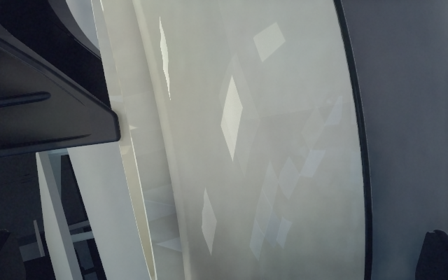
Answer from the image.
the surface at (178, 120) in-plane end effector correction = left: 0.01 m, then up: 0.02 m
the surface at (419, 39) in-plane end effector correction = right: 0.04 m, then up: 0.03 m
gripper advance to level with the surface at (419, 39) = 0.04 m
